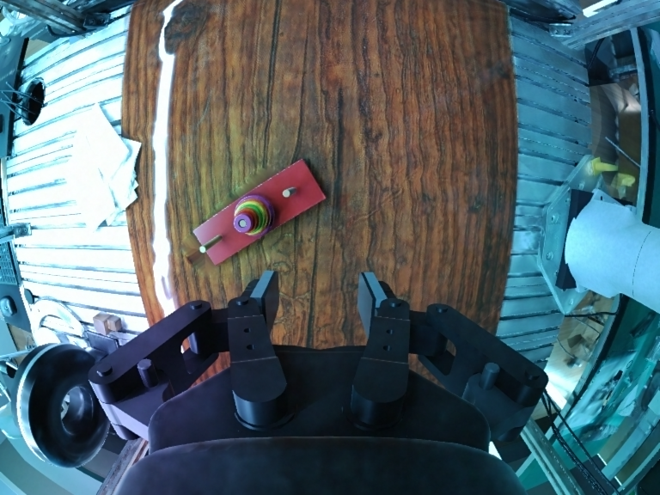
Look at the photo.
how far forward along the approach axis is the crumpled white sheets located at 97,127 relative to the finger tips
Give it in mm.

224 mm.

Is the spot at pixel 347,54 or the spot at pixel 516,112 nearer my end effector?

The spot at pixel 347,54.

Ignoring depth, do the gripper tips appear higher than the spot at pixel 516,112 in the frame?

No.

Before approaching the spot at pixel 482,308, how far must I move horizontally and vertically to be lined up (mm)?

Right by 266 mm and down by 145 mm.

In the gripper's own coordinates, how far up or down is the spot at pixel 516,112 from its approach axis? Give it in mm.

Up by 171 mm.

